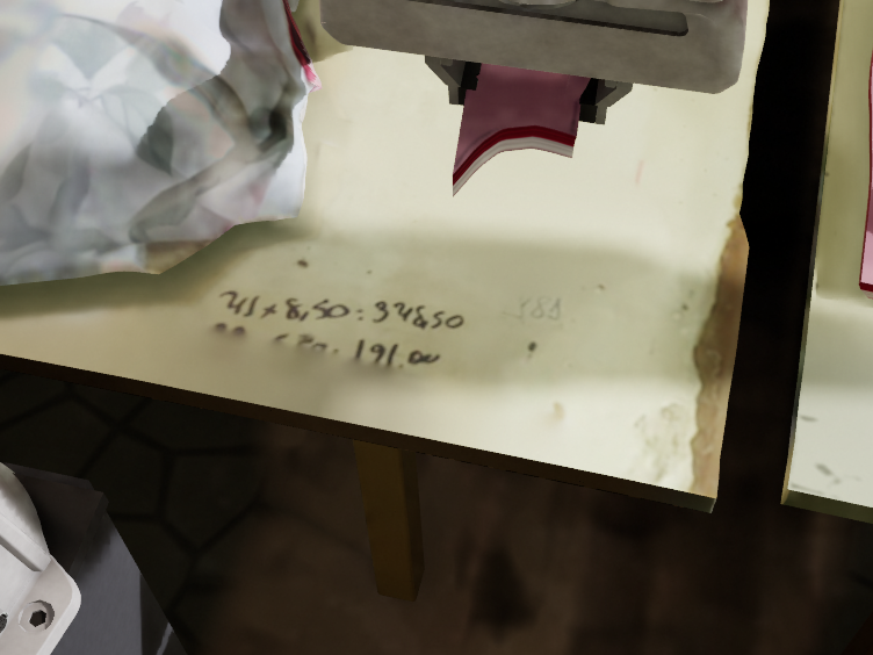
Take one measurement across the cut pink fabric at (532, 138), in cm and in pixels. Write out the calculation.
Real size ≈ 5.9 cm
Edges: (459, 127), (574, 145)
Apparent size = √((574 − 459)² + (145 − 127)²) = 116 px
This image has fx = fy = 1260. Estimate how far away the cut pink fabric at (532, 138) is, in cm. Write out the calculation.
Depth = focal length × real size / apparent size = 1260 × 5.9 / 116 = 64.1 cm
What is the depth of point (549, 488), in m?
1.673
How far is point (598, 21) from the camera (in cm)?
57.1
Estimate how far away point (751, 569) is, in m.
1.623
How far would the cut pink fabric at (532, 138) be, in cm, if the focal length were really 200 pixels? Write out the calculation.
Depth = focal length × real size / apparent size = 200 × 5.9 / 116 = 10.2 cm
